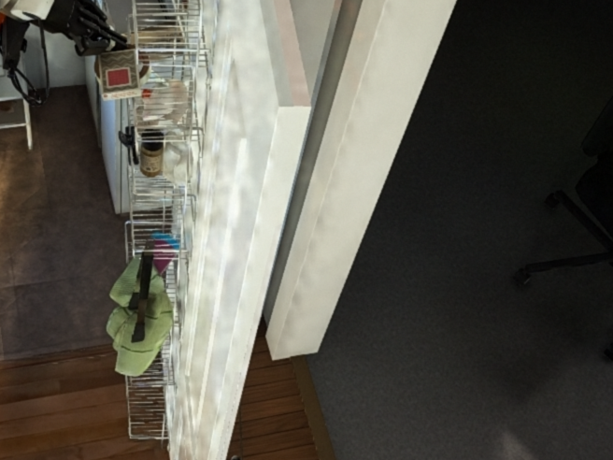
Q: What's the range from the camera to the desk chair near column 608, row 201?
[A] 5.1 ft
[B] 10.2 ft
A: B
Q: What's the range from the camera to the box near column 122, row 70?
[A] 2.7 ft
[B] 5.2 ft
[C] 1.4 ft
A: B
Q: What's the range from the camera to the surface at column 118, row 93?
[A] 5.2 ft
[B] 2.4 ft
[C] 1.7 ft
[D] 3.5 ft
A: A
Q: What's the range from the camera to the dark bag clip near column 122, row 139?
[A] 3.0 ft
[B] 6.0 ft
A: B
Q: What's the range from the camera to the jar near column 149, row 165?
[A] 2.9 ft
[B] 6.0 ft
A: B
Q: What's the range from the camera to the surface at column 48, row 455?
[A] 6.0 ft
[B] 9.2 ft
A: B
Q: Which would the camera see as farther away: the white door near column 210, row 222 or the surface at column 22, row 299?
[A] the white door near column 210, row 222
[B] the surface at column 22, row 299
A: B
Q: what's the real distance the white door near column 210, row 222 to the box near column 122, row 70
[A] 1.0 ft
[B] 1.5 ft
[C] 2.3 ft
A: A
